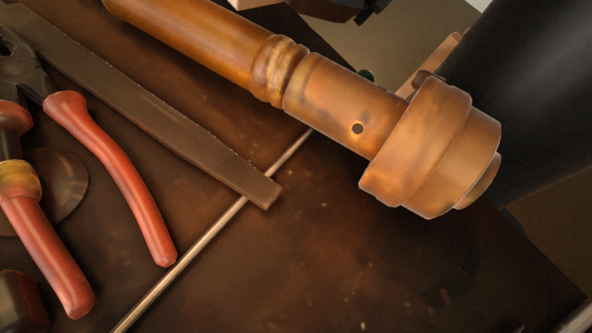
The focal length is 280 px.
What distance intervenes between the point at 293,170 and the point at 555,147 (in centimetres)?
20.7

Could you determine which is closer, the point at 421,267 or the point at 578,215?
the point at 421,267

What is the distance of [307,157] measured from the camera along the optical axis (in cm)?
21.2

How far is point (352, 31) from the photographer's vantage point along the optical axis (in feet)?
5.436

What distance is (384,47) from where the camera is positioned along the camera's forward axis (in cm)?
164.7

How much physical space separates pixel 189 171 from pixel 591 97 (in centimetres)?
27.0

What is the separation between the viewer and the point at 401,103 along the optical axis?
0.176m

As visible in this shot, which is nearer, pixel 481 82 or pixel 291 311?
pixel 291 311

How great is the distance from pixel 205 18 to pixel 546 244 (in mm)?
1522

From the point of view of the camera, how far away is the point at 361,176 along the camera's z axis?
0.214 meters

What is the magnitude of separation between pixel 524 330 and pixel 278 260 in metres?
0.163

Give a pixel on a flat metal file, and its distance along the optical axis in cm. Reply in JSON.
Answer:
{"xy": [169, 132], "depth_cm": 18.6}

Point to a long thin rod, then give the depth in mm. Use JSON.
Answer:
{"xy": [150, 297], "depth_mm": 140}

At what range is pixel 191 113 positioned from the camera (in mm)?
210

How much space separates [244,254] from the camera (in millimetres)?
167

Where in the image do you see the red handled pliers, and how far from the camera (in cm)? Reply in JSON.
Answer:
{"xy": [37, 232], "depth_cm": 13.4}

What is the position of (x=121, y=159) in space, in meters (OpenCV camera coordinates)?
(-0.102, -0.004, 0.166)

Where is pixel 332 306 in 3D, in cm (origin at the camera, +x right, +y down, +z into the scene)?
(2.1, 8.0, 16.3)

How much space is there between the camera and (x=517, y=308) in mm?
187

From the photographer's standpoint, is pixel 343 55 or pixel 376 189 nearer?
pixel 376 189
